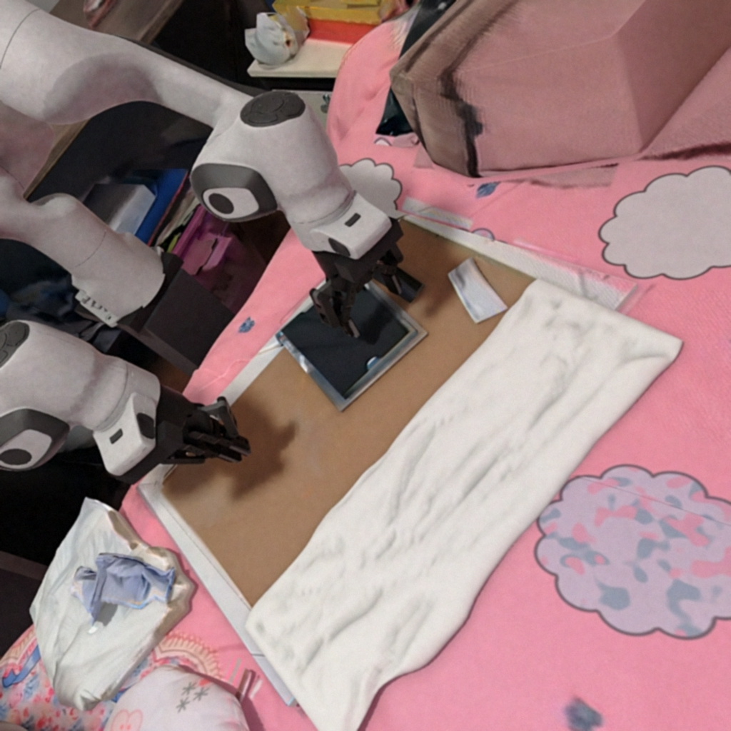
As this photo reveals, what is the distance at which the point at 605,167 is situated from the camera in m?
0.985

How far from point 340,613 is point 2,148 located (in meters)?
0.851

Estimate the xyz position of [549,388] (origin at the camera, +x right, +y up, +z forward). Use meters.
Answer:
(0.223, -0.028, 0.828)

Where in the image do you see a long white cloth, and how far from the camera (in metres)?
(338,619), 0.801 metres

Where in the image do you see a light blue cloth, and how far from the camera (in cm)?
[144, 588], 94.4 cm

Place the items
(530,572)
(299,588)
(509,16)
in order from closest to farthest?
(530,572), (299,588), (509,16)

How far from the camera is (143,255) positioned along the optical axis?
131.2 cm

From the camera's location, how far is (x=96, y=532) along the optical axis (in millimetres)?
1050

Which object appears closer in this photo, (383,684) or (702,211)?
(383,684)

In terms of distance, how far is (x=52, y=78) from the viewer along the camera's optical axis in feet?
2.384

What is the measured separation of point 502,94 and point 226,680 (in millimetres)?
853

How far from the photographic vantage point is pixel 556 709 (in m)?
0.668

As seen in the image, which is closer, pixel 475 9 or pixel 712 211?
pixel 712 211

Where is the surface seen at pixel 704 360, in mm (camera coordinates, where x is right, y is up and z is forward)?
(385, 5, 777)

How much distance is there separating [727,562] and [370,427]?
457mm

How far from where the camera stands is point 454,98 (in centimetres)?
95.9

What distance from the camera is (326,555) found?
857 millimetres

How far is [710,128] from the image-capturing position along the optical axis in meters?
0.924

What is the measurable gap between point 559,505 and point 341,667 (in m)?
0.304
